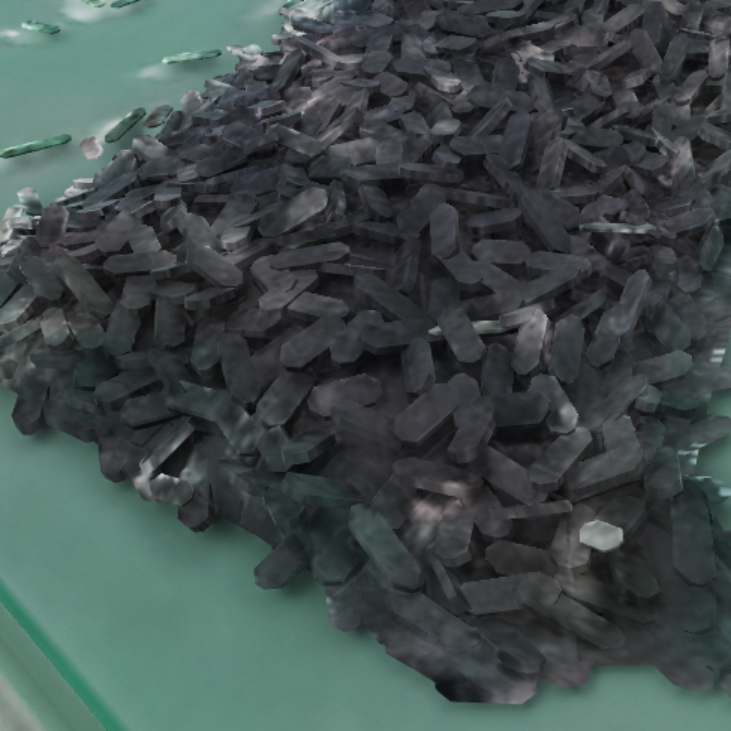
Along the camera's viewing axis, the spot at pixel (173, 183) is 16.3 cm out.
The spot at pixel (164, 469) has a depth from the camera of 13.6 cm.
Seen from the camera, the spot at pixel (498, 366) lies at a depth of 13.0 cm.
In the depth comparison of the spot at pixel (319, 132) and the spot at pixel (510, 289), the closer one is the spot at pixel (510, 289).
The range from the camera to the spot at pixel (547, 534) is 12.1 cm.
The z-distance from the camera to the spot at pixel (565, 487) is 12.2 cm.
